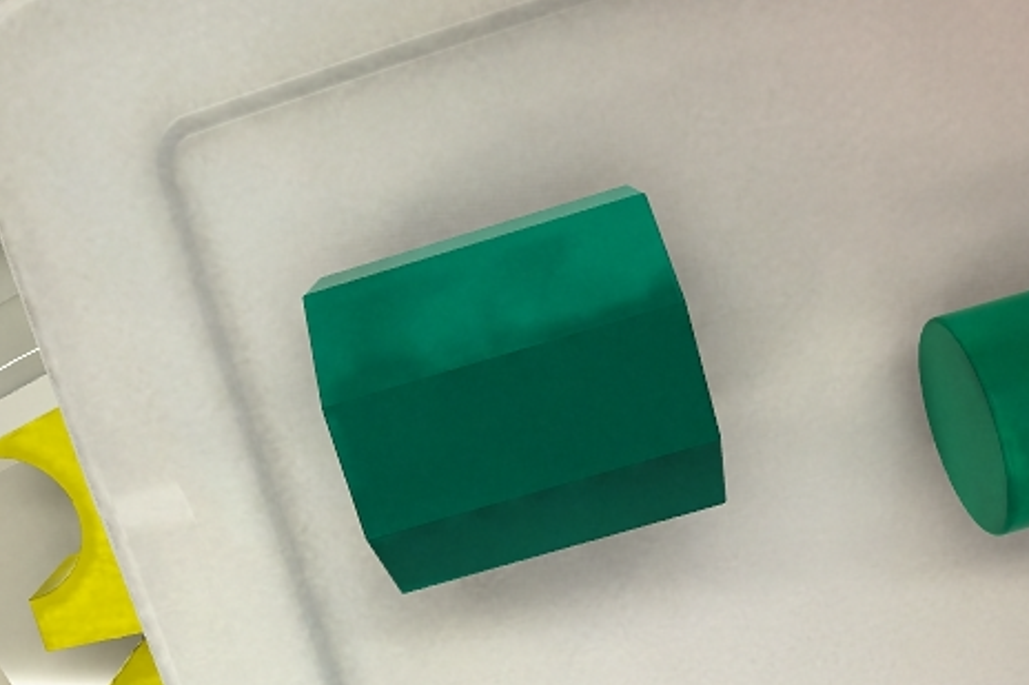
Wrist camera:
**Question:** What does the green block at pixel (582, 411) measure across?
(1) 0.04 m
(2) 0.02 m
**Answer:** 1

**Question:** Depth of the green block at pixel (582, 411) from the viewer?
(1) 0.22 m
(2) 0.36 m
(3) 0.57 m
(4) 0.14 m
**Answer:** 4

